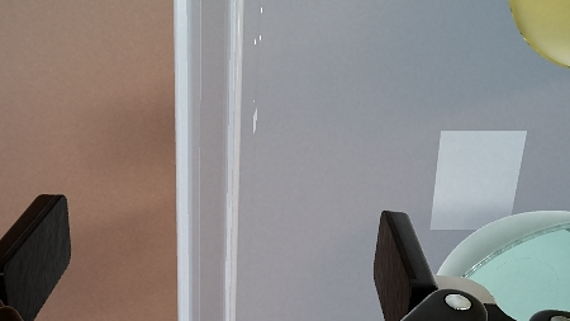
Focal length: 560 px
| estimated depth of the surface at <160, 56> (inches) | 9 |
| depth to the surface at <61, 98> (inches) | 9 |
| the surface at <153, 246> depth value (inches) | 10 |
